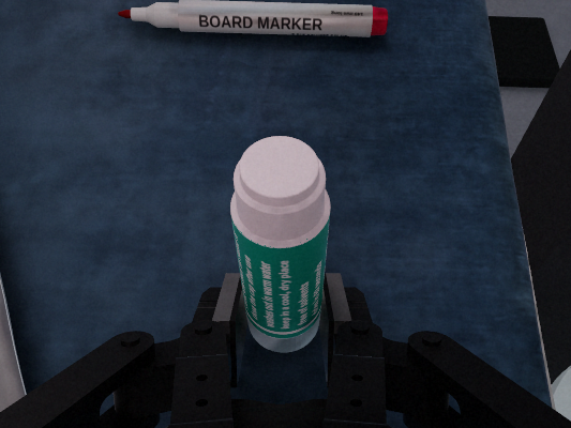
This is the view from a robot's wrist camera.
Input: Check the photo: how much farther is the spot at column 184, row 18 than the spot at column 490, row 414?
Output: Something like 16.7 centimetres.
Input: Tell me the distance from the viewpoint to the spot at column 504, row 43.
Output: About 132.6 centimetres from the camera.
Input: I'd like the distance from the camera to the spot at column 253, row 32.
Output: Roughly 29.7 centimetres.
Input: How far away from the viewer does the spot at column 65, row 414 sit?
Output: The depth is 12.4 centimetres.
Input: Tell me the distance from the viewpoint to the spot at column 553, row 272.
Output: Around 50.8 centimetres.
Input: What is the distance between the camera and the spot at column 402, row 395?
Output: The depth is 15.1 centimetres.
